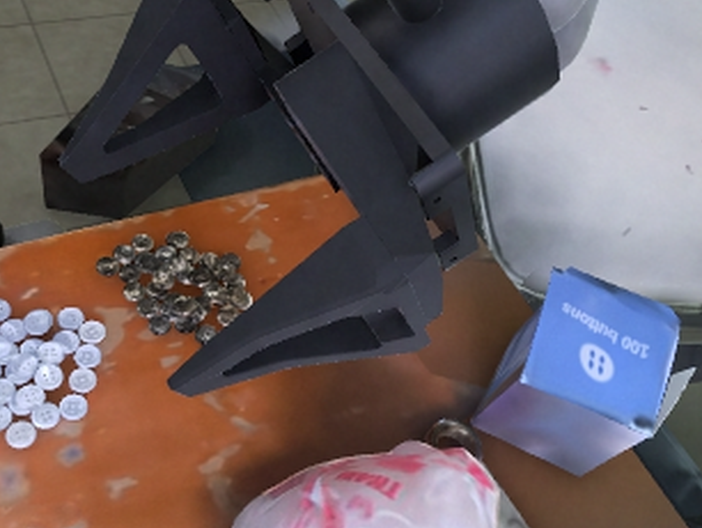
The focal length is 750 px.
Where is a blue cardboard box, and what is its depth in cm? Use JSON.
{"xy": [583, 356], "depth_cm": 38.2}
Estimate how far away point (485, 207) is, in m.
0.69
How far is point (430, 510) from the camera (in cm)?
32.9
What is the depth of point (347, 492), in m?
0.32
